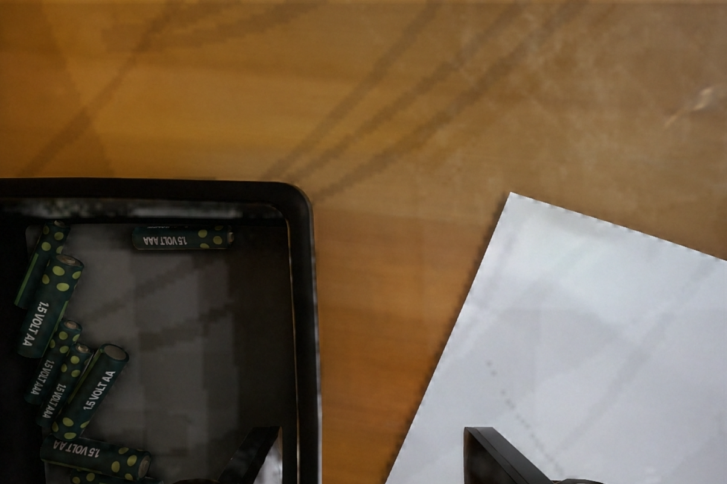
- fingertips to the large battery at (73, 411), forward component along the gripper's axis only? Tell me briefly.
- 4.4 inches ahead.
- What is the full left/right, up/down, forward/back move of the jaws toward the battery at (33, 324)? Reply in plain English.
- 5.8 inches to the left, 1.0 inches up and 4.2 inches forward in the hand's frame.
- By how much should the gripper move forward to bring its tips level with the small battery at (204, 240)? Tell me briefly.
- About 3.8 inches.
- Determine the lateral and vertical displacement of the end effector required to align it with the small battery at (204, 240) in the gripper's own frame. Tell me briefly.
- 2.6 inches to the left and 2.5 inches up, roughly.
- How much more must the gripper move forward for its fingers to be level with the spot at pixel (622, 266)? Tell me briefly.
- Roughly 3.1 inches.
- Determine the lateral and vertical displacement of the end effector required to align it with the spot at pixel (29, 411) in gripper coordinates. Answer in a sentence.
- The sideways and vertical offset from the gripper's axis to the spot at pixel (29, 411) is 6.4 inches to the left and 0.8 inches down.
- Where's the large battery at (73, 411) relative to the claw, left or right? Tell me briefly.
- Left, I think.
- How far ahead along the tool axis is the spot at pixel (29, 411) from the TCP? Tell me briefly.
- 5.0 inches forward.
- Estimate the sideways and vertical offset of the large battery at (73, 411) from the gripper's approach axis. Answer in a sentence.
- The sideways and vertical offset from the gripper's axis to the large battery at (73, 411) is 5.2 inches to the left and 0.6 inches down.
